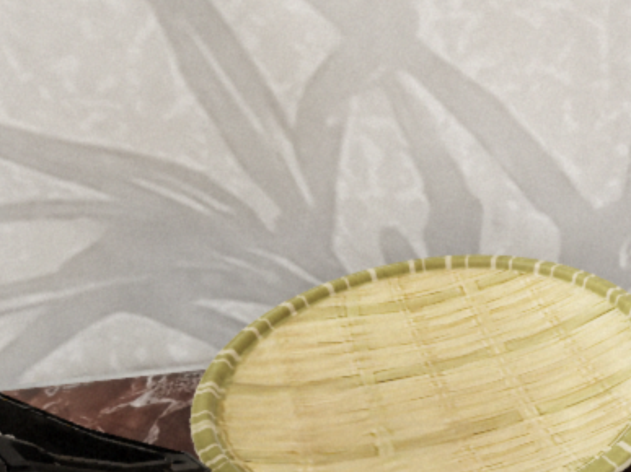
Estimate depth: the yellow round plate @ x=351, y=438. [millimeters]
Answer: Around 309 mm
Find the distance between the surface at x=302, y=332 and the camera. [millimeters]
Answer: Around 369 mm
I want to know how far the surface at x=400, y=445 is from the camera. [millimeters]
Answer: Around 300 mm
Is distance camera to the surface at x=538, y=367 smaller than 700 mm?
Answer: Yes
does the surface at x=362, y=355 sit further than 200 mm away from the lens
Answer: Yes
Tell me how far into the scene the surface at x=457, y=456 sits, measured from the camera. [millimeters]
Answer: Around 287 mm
